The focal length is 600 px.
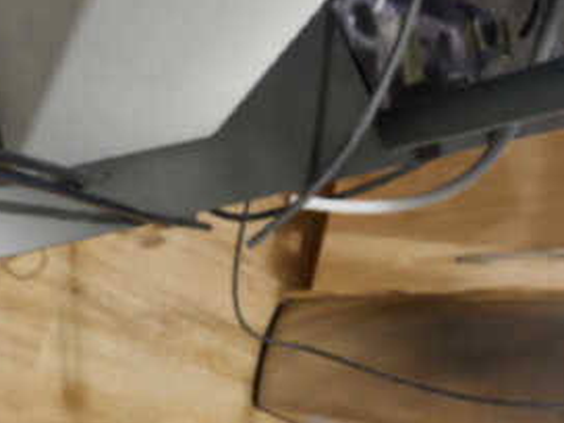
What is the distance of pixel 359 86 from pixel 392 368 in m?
0.773

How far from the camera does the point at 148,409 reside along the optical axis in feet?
3.581

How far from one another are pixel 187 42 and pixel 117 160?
0.076 meters

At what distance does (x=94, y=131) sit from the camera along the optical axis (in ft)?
0.792

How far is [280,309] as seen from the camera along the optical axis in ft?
4.467

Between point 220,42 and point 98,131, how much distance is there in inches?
2.35

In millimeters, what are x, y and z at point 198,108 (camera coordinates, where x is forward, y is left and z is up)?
(281, 41, 46)

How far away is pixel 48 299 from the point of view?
978 mm

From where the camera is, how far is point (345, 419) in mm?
1123

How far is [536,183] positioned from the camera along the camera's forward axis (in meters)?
1.100

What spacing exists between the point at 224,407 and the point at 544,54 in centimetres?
95.1

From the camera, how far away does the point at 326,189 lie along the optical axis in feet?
5.109

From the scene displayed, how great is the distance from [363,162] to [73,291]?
75.2 cm

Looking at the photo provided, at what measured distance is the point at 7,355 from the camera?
908mm

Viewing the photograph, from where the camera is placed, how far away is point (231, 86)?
0.280 m

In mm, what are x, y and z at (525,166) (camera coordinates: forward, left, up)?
(1128, -391, 65)

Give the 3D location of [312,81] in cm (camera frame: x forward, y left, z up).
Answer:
(38.9, -1.3, 7.7)
